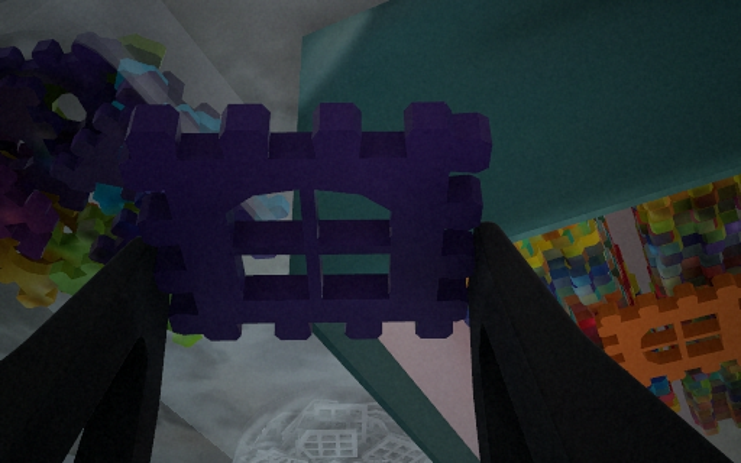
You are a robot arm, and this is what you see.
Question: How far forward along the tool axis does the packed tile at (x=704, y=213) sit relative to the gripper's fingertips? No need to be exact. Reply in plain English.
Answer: The approach depth from the fingertips to the packed tile at (x=704, y=213) is about 0.08 m.

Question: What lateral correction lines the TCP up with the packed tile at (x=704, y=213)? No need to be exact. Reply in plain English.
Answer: The left-right offset of the packed tile at (x=704, y=213) with respect to the end effector is 0.10 m to the right.

